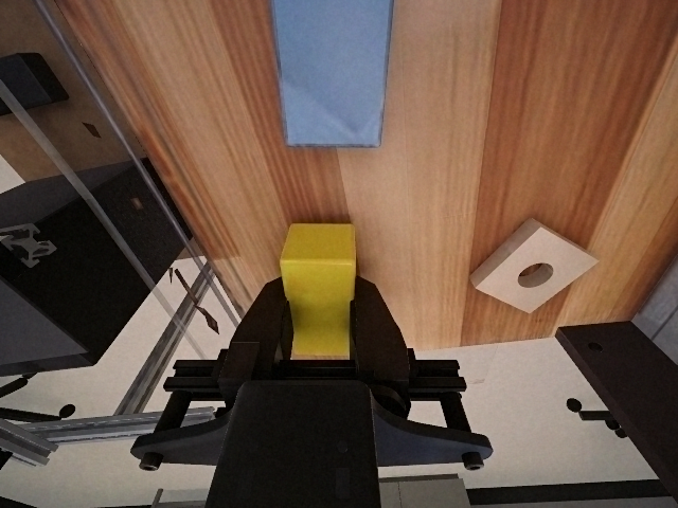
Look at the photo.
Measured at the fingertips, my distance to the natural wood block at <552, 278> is 4.7 inches.
